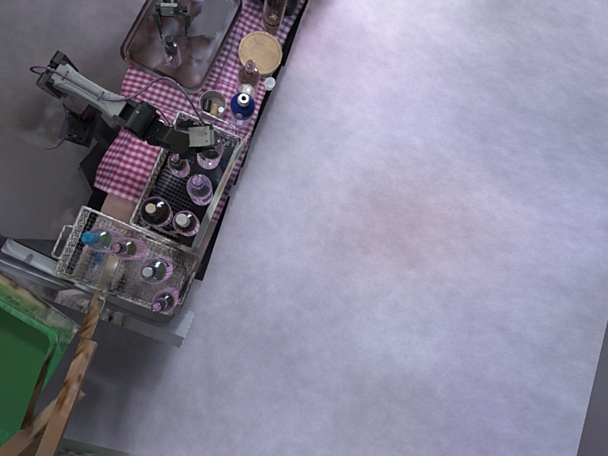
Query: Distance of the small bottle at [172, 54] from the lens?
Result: approximately 1.53m
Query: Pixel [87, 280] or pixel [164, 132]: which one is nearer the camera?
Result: pixel [164, 132]
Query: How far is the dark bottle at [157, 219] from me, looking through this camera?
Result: approximately 1.41m
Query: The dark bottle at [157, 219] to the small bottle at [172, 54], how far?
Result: approximately 0.56m
